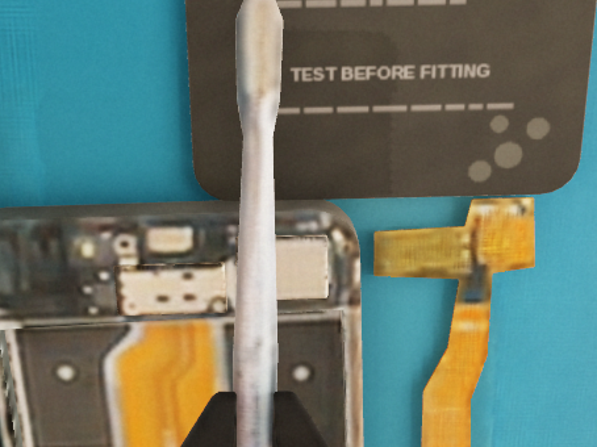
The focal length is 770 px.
Question: In image terms, is the orange flex cable left of the end effector?
Answer: no

Question: vertical offset, wrist-cam image, gripper line to the orange flex cable
Report lengths in m. Round it. Just the number. Count up as positive.
Answer: 0.01

